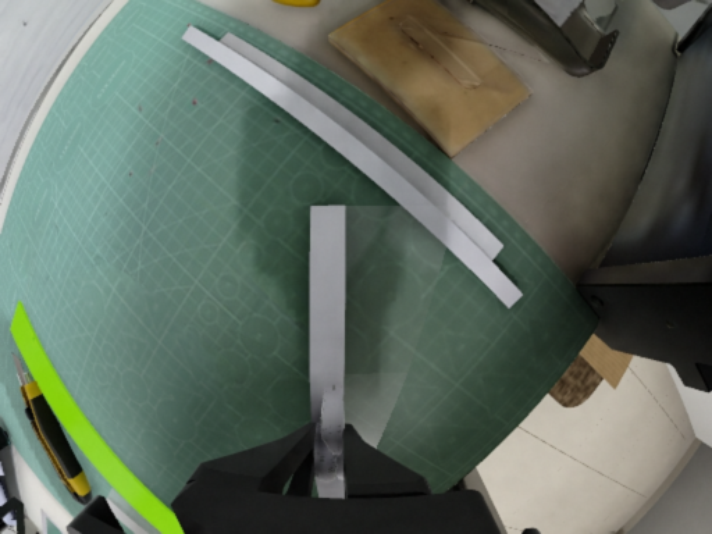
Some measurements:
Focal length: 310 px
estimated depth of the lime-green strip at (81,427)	168 millimetres
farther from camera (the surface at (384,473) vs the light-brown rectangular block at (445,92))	the light-brown rectangular block at (445,92)
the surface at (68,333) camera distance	165 millimetres
